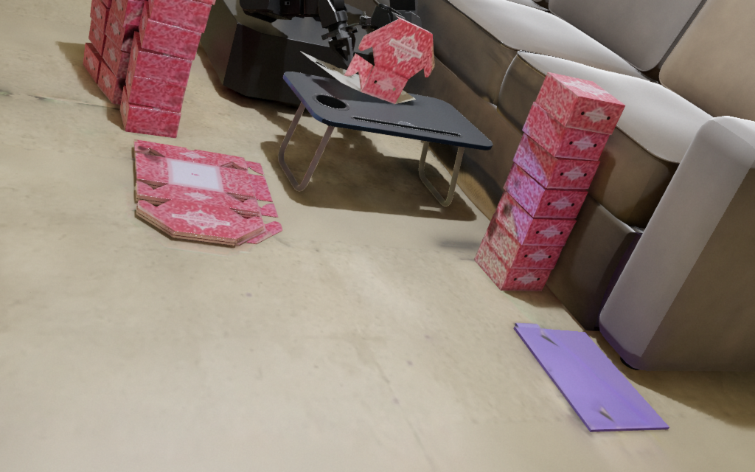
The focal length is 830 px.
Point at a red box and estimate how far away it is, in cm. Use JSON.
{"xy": [561, 169], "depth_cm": 198.0}
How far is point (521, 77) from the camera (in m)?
2.357
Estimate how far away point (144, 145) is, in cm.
216.9
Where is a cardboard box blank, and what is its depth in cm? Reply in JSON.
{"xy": [408, 45], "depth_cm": 229.5}
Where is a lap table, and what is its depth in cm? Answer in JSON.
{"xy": [461, 132], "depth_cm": 235.3}
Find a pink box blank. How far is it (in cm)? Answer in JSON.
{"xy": [197, 188], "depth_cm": 205.9}
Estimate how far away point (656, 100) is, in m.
2.338
